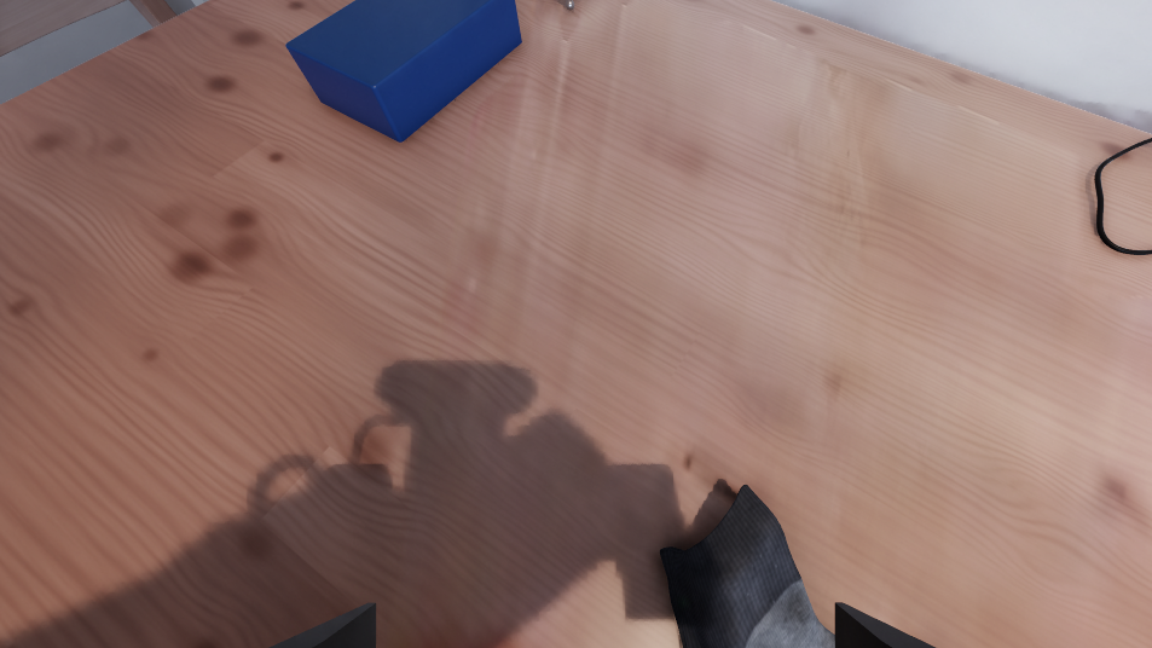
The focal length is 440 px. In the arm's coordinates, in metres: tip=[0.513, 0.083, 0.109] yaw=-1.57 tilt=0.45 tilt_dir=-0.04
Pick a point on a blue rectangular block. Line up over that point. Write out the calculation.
Blue rectangular block: at (423, 57)
Going straight down, the gripper lands at: (607, 590)
Gap right in the picture ≈ -0.134 m
Gap up in the picture ≈ 0.330 m
Picture right, in the arm's axes = (cos(yaw), sin(yaw)) = (cos(-1.57), sin(-1.57)) = (0.001, -1.000)
Picture up, in the arm's axes = (-sin(yaw), cos(yaw)) = (1.000, 0.001)
Move = gap right × picture right + gap up × picture up = -0.134 × (0.001, -1.000) + 0.330 × (1.000, 0.001) = (0.330, 0.134) m
Goal = tip + move = (0.513, 0.083) + (0.330, 0.134) = (0.843, 0.217) m
Distance to move = √(0.330² + 0.134²) = 0.356 m
Lined up already (within 0.02 m)? 0.356 ≥ 0.02, so no
